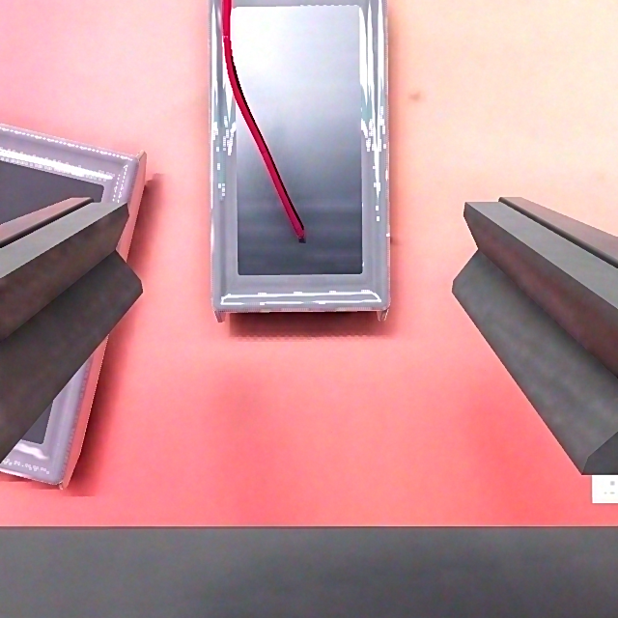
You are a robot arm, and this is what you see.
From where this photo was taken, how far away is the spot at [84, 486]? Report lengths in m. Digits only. 0.160
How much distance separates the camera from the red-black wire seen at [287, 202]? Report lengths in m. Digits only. 0.135
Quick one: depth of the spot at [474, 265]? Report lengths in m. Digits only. 0.097
